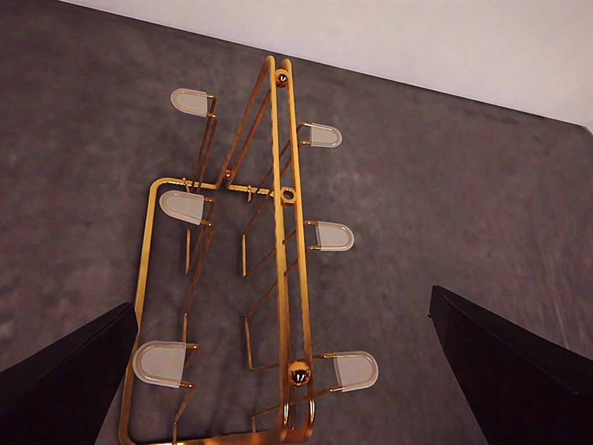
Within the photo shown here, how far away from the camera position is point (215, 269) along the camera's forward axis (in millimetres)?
364

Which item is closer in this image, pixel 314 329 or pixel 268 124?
pixel 314 329

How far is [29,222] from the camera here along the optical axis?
328 mm

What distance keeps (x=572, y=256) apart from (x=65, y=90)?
25.85 inches

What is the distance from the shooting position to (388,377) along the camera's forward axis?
0.372 m

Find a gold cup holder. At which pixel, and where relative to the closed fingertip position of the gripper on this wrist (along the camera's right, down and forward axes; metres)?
[357,371], offset (0.036, 0.050, 0.081)

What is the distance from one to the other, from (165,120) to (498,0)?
0.441 m

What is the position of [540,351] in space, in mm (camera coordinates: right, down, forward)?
(55, 29, 90)

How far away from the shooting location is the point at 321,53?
55.1cm

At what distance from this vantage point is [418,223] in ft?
1.578

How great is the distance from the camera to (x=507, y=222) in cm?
53.9

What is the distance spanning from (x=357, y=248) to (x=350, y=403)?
0.156m

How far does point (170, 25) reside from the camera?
0.493 m

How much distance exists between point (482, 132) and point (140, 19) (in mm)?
510

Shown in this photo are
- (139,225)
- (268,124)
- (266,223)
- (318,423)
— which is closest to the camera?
(318,423)

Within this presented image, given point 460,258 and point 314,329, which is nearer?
point 314,329

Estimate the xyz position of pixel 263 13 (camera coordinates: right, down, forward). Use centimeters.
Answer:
(-4.1, -25.8, 49.1)

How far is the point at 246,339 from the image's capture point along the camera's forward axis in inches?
13.52
